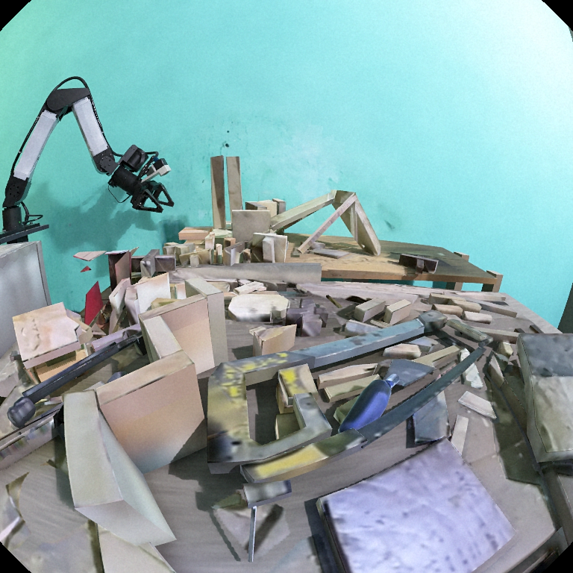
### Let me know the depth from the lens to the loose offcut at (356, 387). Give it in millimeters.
272 mm

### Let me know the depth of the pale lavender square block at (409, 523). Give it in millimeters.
122 mm

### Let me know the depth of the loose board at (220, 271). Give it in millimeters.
498 mm

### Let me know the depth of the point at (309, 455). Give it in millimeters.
154 mm

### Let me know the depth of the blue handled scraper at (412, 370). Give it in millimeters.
284 mm

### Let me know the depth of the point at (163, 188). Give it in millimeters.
710 mm

